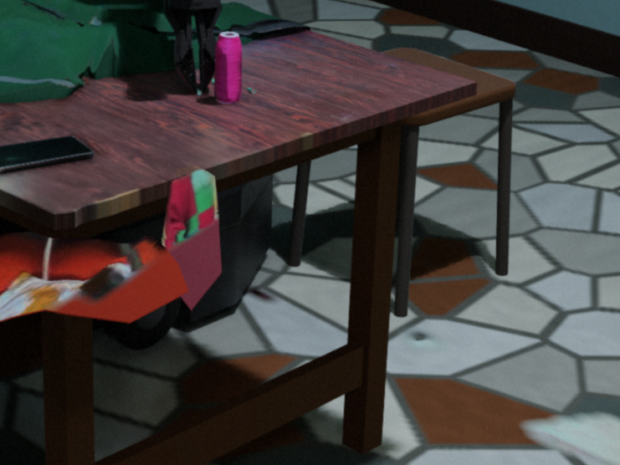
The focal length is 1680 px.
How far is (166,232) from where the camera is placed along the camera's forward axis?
2101 millimetres

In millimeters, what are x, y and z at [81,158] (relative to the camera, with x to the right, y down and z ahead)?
(-313, -102, 2305)

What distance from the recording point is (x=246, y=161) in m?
2.354

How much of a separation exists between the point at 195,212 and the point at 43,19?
816 mm

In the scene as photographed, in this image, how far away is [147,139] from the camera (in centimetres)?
239.7

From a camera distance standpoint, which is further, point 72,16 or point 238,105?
point 72,16

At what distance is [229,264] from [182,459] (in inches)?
32.45

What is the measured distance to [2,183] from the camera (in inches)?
87.48

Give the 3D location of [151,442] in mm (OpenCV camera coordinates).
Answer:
(-241, 320, 2559)

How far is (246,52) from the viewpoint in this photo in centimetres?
279.7

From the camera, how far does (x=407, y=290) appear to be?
3448 mm

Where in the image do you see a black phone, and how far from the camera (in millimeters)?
[53,153], 2301 millimeters

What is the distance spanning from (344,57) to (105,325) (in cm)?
78.3

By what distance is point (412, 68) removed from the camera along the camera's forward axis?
9.014 ft

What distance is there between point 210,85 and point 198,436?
549 mm

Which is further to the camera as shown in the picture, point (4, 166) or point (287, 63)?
point (287, 63)

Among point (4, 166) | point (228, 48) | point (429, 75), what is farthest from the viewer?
point (429, 75)

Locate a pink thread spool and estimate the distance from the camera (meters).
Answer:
[223,90], 2.540 meters

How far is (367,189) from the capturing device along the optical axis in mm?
2771
